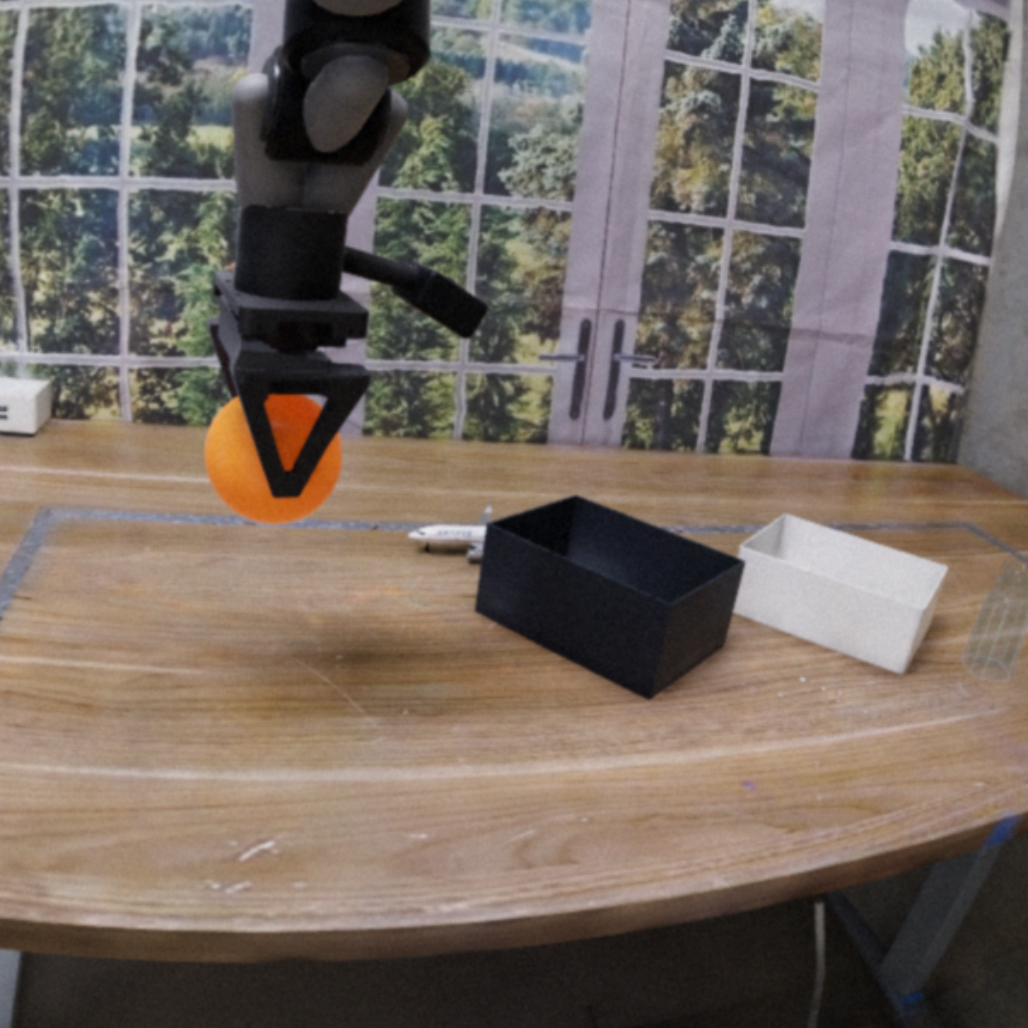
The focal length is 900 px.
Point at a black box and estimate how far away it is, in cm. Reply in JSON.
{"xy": [605, 613], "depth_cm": 59.5}
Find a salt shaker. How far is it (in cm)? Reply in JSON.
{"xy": [1016, 583], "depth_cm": 62.9}
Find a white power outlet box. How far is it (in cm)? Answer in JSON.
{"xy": [14, 398], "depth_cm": 86.3}
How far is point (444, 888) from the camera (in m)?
0.389
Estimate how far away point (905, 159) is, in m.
1.171
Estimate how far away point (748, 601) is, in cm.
71.4
